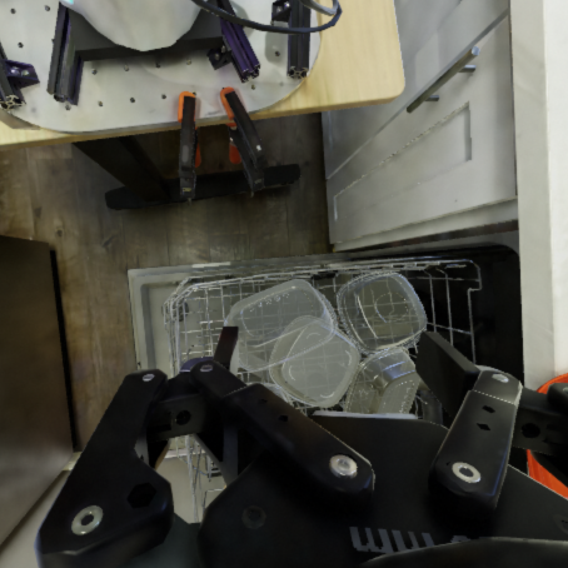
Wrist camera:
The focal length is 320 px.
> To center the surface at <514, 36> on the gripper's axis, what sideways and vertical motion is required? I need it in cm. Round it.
right: 25 centimeters, up: 24 centimeters
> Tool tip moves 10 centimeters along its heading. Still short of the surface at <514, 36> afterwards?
yes
